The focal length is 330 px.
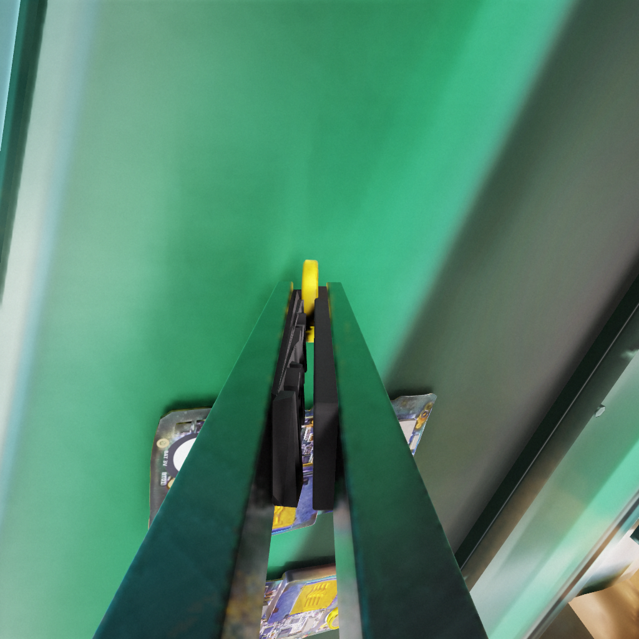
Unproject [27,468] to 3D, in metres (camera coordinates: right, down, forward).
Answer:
(-0.095, 0.048, 0.106)

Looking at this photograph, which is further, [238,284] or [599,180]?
[599,180]

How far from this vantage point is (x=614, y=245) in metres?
0.18

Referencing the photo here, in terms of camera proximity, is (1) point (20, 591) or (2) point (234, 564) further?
(1) point (20, 591)

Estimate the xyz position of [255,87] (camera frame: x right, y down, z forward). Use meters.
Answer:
(-0.018, -0.064, 0.090)

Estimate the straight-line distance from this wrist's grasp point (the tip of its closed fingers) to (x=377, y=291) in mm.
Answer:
55

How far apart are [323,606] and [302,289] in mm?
213

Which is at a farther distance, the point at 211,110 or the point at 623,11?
the point at 623,11

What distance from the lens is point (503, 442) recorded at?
22.4cm

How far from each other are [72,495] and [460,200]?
18.2 cm

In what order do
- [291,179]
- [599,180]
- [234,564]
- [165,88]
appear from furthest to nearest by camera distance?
[599,180] > [291,179] > [165,88] > [234,564]

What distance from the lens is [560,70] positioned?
126 millimetres

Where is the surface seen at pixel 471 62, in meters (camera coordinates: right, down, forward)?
(0.052, -0.088, 0.111)

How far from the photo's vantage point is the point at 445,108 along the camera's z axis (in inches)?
4.49

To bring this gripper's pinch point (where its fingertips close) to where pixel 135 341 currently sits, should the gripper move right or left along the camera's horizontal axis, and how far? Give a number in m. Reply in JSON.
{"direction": "left", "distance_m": 0.056}

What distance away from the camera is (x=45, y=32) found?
0.07 metres

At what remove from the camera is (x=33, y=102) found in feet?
0.24

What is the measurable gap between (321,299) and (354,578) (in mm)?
54

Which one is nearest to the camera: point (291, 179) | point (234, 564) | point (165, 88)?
point (234, 564)

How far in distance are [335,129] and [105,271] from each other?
81 mm

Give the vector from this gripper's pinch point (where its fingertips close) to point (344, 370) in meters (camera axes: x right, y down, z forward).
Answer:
(0.006, 0.007, -0.041)

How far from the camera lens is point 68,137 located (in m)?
0.08

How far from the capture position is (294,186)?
0.343ft

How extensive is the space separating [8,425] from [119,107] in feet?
0.32

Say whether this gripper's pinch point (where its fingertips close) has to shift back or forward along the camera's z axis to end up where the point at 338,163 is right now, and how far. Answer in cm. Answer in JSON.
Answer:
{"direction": "forward", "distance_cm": 2.1}

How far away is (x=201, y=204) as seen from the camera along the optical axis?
96 mm

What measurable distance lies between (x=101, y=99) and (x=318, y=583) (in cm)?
23.3
